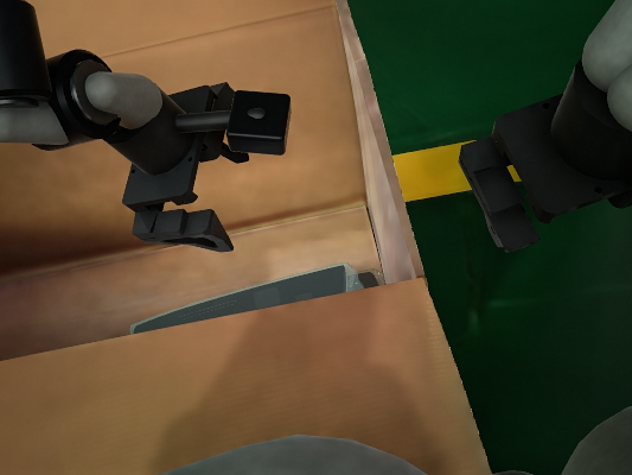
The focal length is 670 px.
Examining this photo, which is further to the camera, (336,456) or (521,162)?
(521,162)

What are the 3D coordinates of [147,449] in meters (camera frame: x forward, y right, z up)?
(0.373, -0.095, -0.119)

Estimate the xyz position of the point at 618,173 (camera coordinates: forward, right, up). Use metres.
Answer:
(0.351, 0.155, 0.033)

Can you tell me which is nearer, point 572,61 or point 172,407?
point 172,407

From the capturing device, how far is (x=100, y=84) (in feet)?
1.35

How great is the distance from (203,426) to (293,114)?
506mm

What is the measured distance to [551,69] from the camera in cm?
109.5

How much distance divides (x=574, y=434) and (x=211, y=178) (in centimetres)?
51.9

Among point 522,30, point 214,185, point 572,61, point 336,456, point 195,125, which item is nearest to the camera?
point 336,456

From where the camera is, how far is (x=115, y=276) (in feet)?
3.02

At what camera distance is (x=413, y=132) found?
3.437ft

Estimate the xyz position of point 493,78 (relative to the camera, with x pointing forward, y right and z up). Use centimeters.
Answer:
(110.2, 28.9, 25.7)

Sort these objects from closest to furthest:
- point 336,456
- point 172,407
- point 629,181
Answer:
point 336,456 → point 629,181 → point 172,407

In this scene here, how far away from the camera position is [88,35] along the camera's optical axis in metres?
0.69

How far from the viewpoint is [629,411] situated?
20.8 cm

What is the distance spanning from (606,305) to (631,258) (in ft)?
0.27

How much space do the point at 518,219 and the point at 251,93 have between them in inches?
8.36

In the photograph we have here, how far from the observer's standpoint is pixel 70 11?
26.31 inches

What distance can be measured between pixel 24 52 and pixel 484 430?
1.903ft

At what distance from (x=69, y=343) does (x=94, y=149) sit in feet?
0.83

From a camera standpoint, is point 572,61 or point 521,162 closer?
point 521,162

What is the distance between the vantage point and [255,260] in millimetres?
901

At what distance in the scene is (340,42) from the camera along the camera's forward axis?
0.75 m
